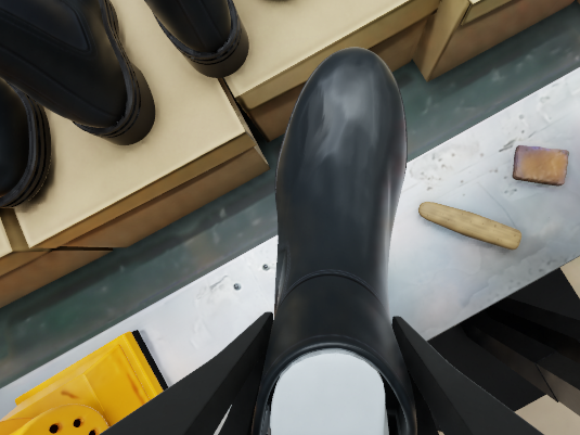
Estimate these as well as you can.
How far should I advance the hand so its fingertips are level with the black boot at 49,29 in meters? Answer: 0.145
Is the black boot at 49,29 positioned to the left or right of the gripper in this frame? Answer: left
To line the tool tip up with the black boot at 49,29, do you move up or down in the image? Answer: up
